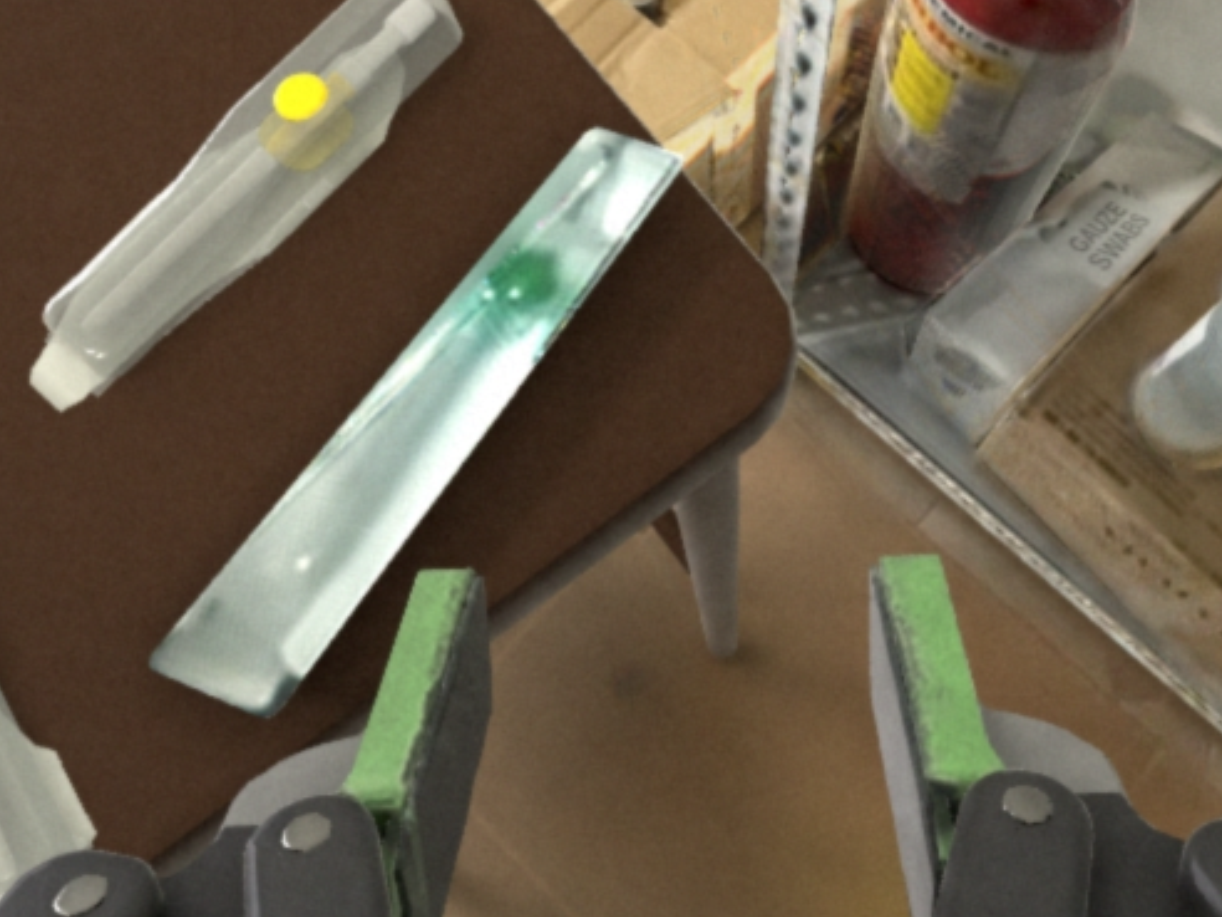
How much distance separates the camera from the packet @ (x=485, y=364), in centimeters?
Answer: 24.7 centimeters
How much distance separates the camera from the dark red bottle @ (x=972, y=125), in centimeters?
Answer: 72.2 centimeters
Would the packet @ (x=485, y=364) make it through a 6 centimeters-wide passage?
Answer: yes
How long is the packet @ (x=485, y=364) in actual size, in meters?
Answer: 0.141 meters
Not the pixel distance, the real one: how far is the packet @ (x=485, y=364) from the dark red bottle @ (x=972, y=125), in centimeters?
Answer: 53.7 centimeters
